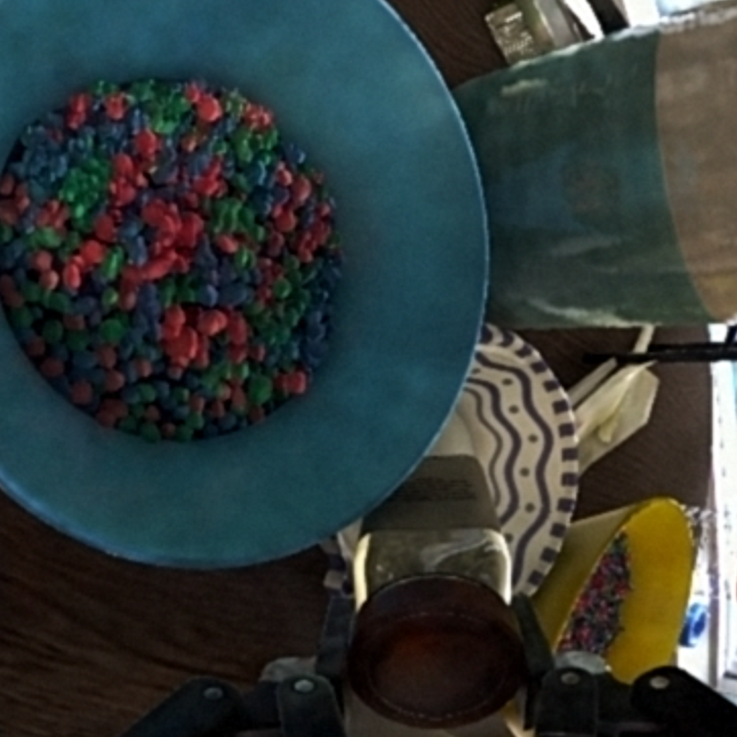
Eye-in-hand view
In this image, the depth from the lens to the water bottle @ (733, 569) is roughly 32.3 cm.
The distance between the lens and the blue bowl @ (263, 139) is 19.6 cm.
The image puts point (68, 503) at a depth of 12.6 cm.
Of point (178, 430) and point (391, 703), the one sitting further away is point (178, 430).
